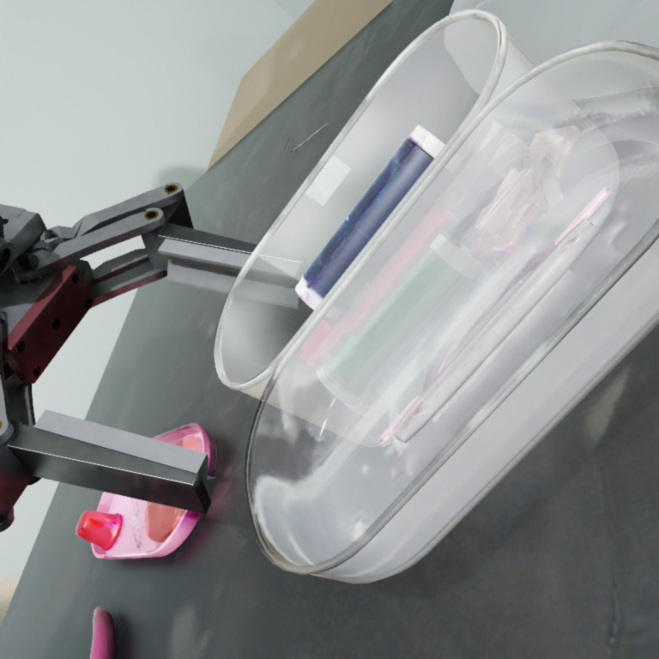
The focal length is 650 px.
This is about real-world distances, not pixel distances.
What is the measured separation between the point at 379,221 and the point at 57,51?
166.4cm

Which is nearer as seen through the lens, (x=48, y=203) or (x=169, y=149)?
(x=48, y=203)

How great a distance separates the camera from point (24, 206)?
1.419 m

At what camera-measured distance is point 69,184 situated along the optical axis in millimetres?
1497

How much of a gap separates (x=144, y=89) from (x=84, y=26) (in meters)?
0.200

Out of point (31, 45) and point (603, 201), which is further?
point (31, 45)

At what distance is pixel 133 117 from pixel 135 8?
33.8 centimetres

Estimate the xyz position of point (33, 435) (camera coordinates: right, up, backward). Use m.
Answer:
(-0.098, -0.035, -0.215)

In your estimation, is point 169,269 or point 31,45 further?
point 31,45

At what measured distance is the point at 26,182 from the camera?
4.709 ft

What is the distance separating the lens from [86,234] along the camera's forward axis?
0.272 metres

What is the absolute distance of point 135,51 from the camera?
1707mm

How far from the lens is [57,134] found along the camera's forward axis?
1.512m

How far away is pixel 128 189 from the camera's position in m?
1.589

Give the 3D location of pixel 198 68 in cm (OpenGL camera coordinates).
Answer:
(-36.7, 73.2, -182.7)

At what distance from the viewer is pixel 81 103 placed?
157.0 cm

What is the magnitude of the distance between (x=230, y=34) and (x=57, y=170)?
75.6 cm
